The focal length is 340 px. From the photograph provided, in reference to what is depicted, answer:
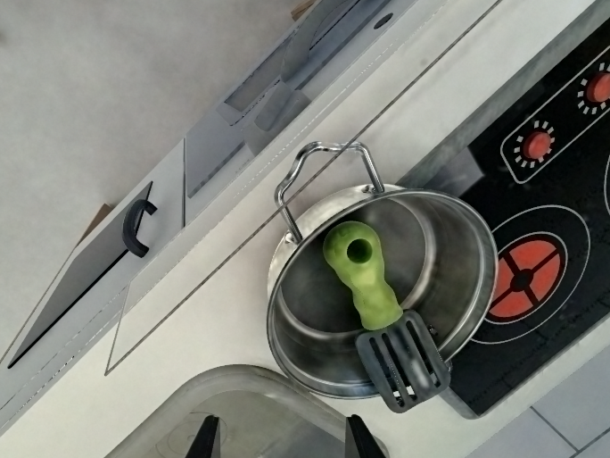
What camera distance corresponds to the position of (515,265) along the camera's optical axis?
0.20m

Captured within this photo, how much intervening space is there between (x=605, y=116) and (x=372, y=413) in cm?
20.6

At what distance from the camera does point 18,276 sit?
0.74m

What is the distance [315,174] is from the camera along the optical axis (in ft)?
0.36

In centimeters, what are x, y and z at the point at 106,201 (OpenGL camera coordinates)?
(-46.9, 6.5, -74.1)

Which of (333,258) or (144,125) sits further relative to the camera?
(144,125)

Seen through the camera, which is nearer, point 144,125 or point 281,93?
point 281,93

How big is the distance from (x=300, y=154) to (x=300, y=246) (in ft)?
0.10

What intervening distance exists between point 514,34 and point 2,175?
88.9 cm

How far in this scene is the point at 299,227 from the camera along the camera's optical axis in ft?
0.44

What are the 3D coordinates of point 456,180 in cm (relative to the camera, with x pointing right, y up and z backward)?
(6.9, 2.3, -16.7)

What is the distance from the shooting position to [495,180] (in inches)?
6.87

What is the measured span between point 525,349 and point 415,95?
190mm

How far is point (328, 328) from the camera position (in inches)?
6.97

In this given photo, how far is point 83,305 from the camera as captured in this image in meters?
0.24

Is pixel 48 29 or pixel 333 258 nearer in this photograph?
pixel 333 258

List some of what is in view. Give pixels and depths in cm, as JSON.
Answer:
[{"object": "spatula", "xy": [370, 270], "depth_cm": 13.8}, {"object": "toy oven door", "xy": [329, 15], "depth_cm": 35.2}]

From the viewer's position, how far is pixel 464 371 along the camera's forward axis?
9.07 inches
